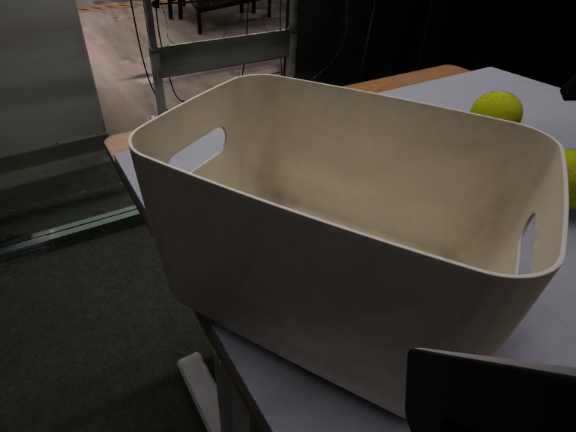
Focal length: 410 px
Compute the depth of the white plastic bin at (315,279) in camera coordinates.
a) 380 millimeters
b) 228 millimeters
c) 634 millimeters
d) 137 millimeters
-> b
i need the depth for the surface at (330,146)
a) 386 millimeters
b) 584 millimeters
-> a
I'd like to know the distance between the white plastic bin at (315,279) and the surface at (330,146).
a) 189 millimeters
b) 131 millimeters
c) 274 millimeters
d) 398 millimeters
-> a
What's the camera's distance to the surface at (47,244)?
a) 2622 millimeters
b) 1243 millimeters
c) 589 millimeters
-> b
